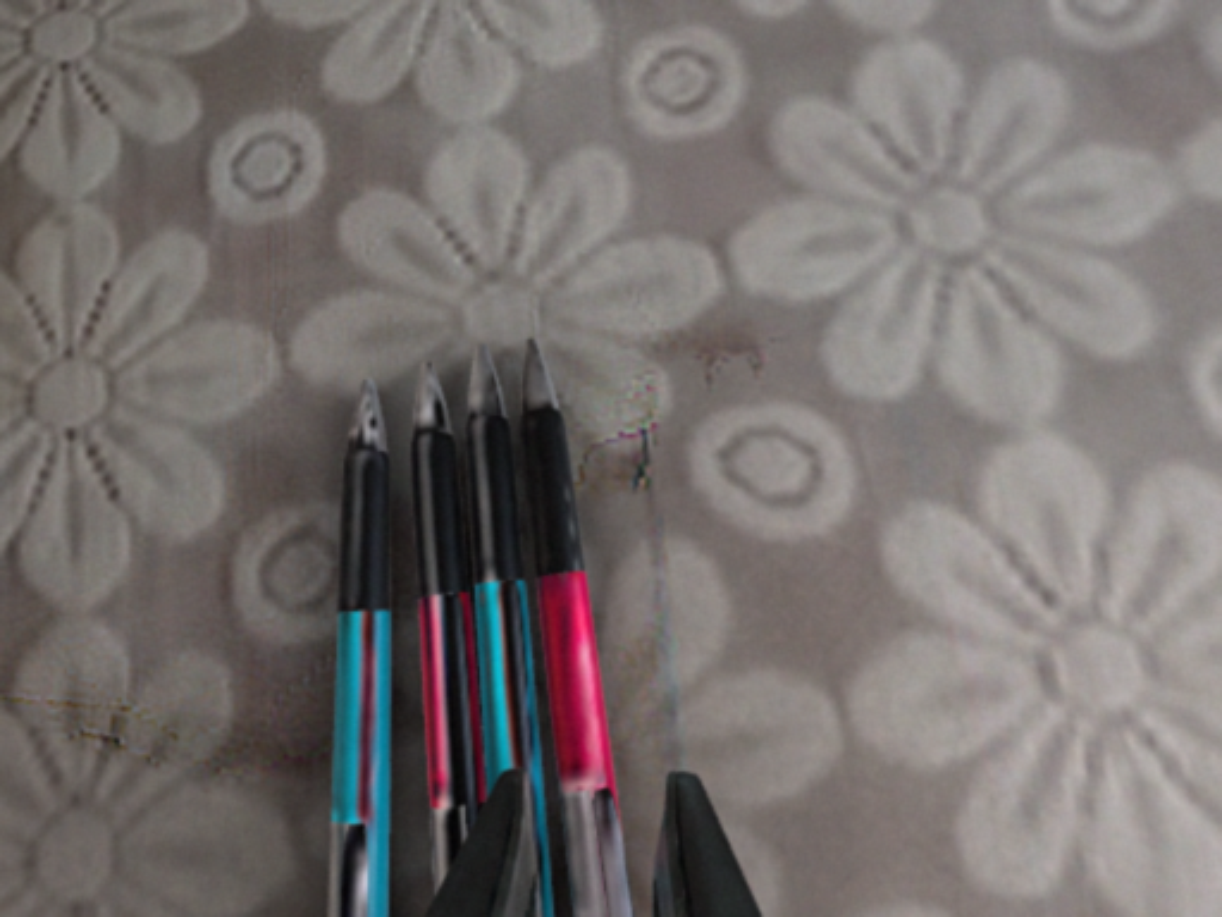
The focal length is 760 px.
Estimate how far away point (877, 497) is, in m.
0.156
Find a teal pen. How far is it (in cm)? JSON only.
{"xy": [352, 717], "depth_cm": 14.3}
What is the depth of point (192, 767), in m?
0.153
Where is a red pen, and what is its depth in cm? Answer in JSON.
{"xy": [459, 784], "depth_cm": 14.0}
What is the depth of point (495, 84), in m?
0.184
